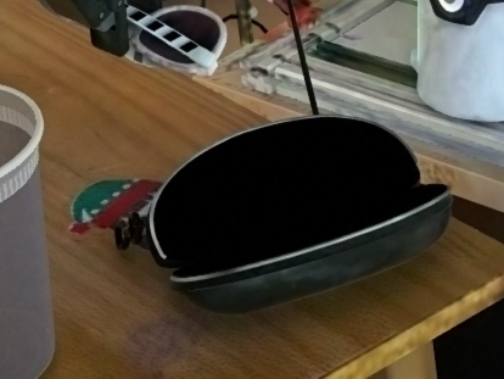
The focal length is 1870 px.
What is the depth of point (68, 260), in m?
1.083
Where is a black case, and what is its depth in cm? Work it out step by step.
Location: (369, 201)
Edge pixels: (151, 251), (418, 169)
Apparent size = sqrt((418 - 151)^2 + (251 - 169)^2) = 279 px
Actual size: about 16.5 cm
Depth = focal length * actual size / apparent size = 1870 * 16.5 / 279 = 110.6 cm
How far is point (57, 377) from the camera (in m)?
0.984
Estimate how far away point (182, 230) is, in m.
1.069
